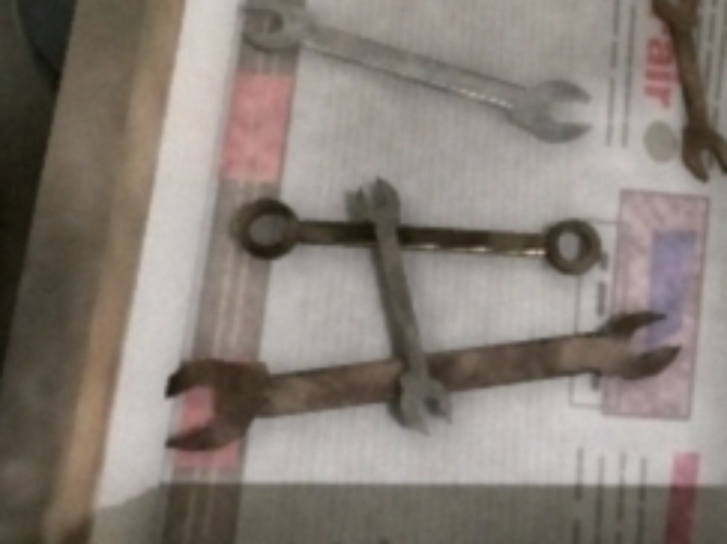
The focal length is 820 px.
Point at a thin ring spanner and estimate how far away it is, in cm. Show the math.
Location: (534, 246)
Edge pixels: (400, 248), (601, 248)
Size in pixels = 601 - 400 = 201 px
True size ≈ 7.3 cm
Depth = focal length × true size / size in pixels = 820 × 7.3 / 201 = 29.8 cm
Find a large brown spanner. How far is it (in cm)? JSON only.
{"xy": [261, 396], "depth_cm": 28.3}
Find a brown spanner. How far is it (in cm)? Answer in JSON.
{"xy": [683, 49], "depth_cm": 31.8}
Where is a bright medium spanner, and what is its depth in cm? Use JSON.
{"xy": [525, 118], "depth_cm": 30.7}
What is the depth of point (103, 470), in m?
0.25
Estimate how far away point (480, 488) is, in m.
0.29
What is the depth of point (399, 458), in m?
0.29
